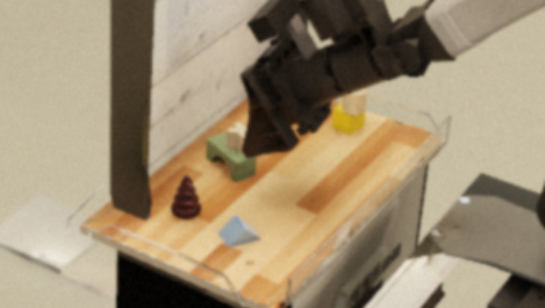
Q: Tell me the distance from the camera to the dark red tiered tree at (185, 194). Use metres. Number only.
A: 1.70
Q: How much distance separates the camera from the green arch block at (239, 171), in metres? Number only.
A: 1.77
Q: How far is the surface at (277, 110) from me, looking through this camera, in metres? Number only.
A: 1.65
Q: How far does the blue-grey triangular block at (234, 228) lie from the point of view of this shot, in metres? Number only.
A: 1.69
